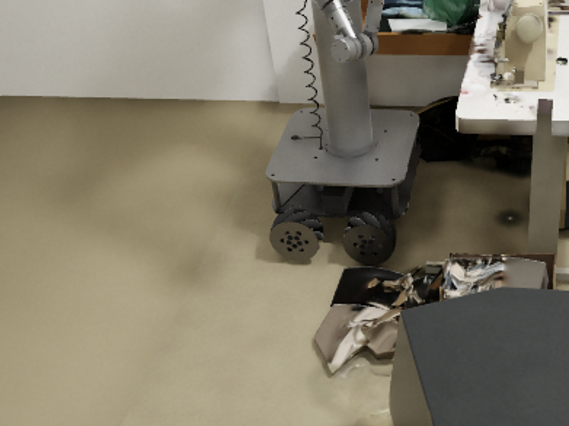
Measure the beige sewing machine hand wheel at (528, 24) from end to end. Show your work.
Real size ≈ 7.8 cm
Endpoints: (528, 13), (528, 43)
Size in pixels = 43 − 13 = 30 px
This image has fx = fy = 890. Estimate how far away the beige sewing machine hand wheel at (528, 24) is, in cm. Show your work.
Distance from the camera = focal length × real size ÷ size in pixels = 890 × 7.8 ÷ 30 = 231.4 cm
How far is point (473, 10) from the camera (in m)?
3.328
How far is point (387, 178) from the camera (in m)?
2.990
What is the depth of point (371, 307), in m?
2.872
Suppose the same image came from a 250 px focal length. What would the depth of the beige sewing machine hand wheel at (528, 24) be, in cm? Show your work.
Distance from the camera = focal length × real size ÷ size in pixels = 250 × 7.8 ÷ 30 = 65.0 cm
